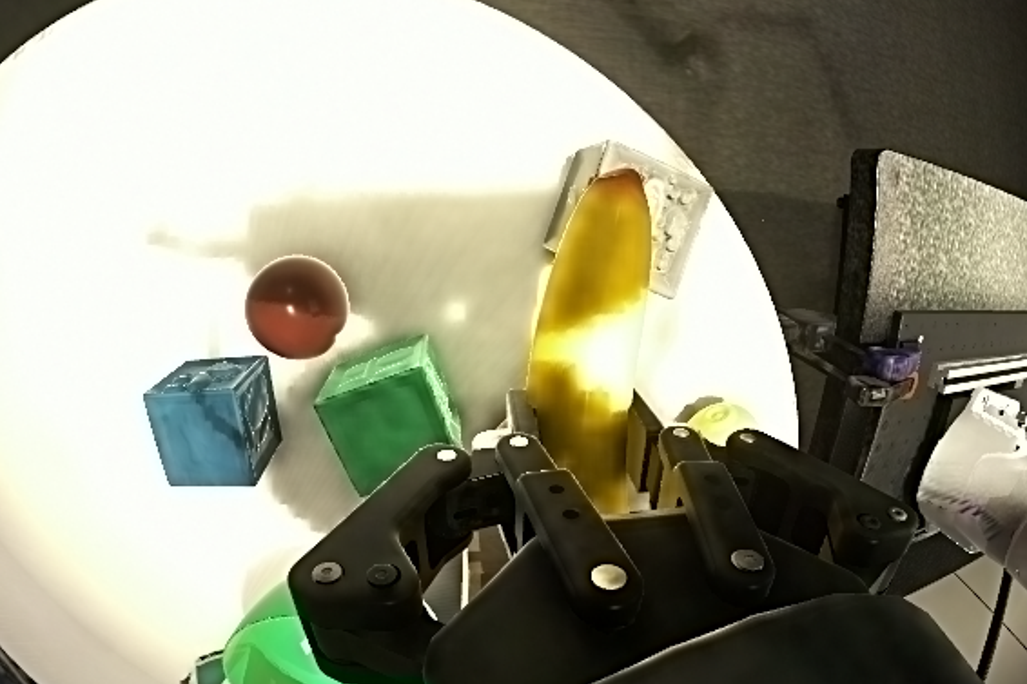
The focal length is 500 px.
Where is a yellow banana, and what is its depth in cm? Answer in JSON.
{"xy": [592, 244], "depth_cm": 13.9}
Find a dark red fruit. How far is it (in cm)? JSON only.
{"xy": [291, 293], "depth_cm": 20.7}
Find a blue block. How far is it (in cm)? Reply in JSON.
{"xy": [233, 445], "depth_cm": 22.7}
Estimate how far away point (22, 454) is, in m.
0.283
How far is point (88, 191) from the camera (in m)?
0.225
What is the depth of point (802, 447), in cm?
155.9
